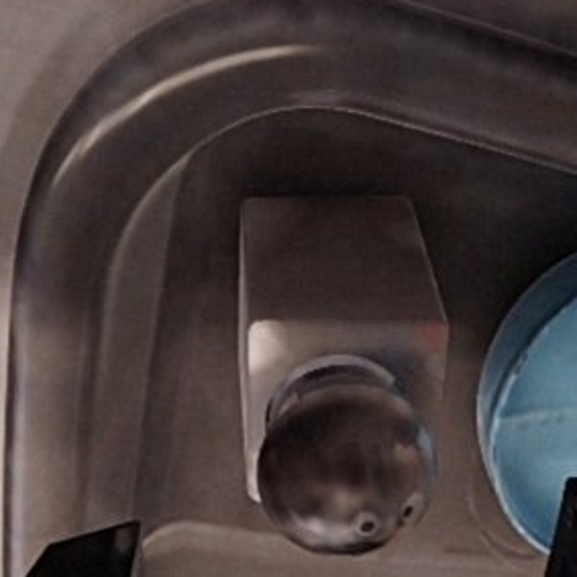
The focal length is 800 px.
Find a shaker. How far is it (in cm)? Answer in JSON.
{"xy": [323, 441], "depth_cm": 10.0}
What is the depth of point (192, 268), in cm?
17.5
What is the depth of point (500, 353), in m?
0.161
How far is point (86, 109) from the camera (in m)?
0.099
